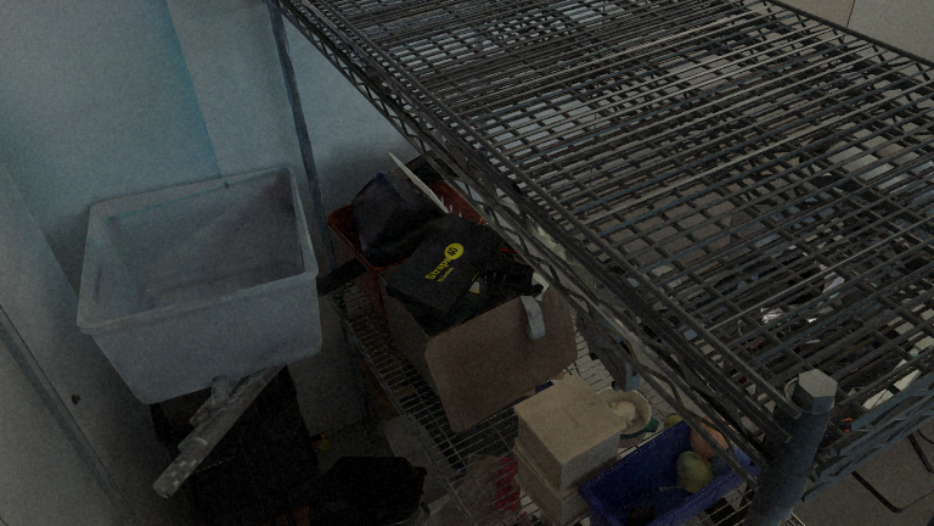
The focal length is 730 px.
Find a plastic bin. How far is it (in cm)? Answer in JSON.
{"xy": [172, 289], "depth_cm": 178.1}
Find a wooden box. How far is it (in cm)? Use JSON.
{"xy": [573, 424], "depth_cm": 131.0}
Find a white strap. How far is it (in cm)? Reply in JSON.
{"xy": [533, 311], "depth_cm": 157.6}
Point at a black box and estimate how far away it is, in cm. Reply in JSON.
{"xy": [432, 272], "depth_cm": 158.1}
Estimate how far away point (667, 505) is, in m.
1.42
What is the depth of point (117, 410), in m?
1.76
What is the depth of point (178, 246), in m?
1.76
